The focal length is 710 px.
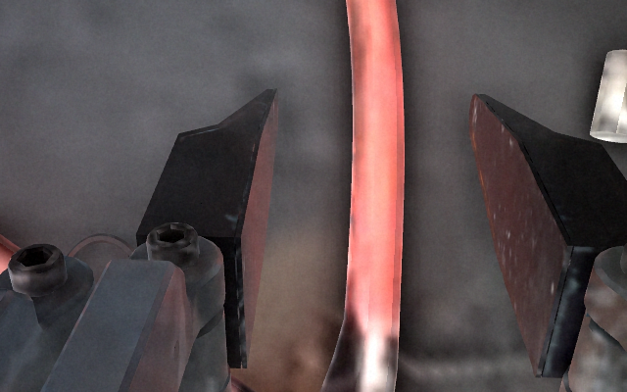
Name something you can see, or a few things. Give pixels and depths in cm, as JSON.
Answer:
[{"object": "pliers", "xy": [381, 248], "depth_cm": 14.2}]

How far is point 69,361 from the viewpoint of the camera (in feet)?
0.171

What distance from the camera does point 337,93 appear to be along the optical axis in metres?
0.157

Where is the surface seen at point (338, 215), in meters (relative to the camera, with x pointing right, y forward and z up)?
(0.005, 0.156, -0.004)

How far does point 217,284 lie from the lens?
7.4 centimetres

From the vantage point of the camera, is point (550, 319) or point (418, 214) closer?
point (550, 319)

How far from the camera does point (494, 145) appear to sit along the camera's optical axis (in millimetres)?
116

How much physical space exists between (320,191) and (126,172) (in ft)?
0.141

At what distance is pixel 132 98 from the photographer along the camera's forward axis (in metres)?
0.158

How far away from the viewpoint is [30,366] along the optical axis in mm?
63

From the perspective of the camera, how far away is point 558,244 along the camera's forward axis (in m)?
0.083

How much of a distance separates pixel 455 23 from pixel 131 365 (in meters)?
0.126

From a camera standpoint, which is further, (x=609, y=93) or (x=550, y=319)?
(x=609, y=93)

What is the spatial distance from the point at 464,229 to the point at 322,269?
0.032 m

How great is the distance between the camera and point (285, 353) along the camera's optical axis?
0.154 m

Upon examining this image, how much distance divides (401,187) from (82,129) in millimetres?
71

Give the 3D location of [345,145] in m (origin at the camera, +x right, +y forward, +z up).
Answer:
(0.007, 0.157, 0.011)
